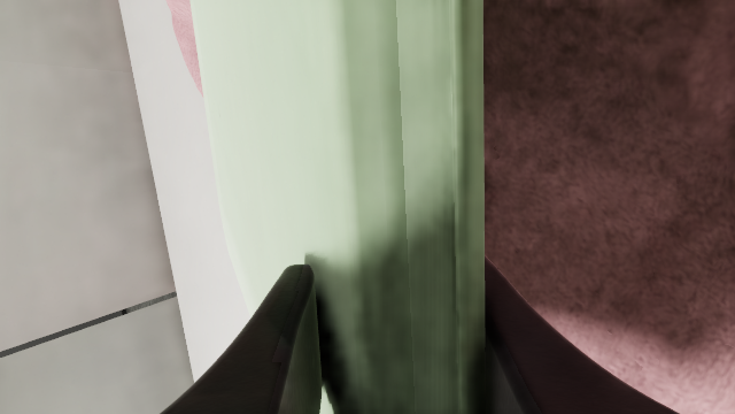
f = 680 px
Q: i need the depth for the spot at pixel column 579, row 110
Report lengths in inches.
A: 6.4 inches
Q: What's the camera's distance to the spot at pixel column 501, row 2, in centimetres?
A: 17.4 centimetres
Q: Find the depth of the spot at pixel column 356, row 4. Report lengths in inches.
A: 3.0 inches
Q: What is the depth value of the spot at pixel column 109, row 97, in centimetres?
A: 48.5 centimetres
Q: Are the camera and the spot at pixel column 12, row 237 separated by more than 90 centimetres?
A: nope
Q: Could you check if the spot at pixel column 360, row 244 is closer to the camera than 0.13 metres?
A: yep
